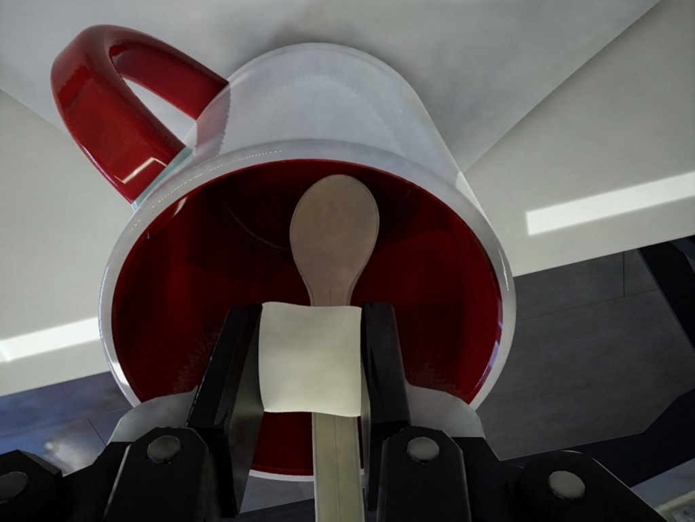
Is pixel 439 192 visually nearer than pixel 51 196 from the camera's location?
Yes

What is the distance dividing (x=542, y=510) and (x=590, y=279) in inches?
51.32

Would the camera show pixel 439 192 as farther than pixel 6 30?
No

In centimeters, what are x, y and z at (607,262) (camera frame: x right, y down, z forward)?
(59.1, 0.2, 123.6)

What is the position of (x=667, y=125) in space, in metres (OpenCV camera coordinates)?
(0.125, -0.053, 0.213)

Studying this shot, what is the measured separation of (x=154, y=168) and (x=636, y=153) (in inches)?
7.46

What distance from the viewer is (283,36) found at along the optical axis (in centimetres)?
19.3

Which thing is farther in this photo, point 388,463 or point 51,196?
point 51,196

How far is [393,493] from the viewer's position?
0.070 metres

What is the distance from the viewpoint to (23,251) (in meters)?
0.232

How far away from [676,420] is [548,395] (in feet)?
3.232

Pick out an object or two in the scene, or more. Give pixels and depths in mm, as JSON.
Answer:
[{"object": "spoon", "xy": [339, 224], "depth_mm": 203}]

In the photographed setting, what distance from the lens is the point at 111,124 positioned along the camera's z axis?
113 mm

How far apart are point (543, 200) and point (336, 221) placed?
0.090 meters

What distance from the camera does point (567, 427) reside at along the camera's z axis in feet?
4.856

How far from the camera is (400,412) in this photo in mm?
86

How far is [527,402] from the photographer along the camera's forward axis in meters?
1.431

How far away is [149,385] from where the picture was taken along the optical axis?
0.133 metres
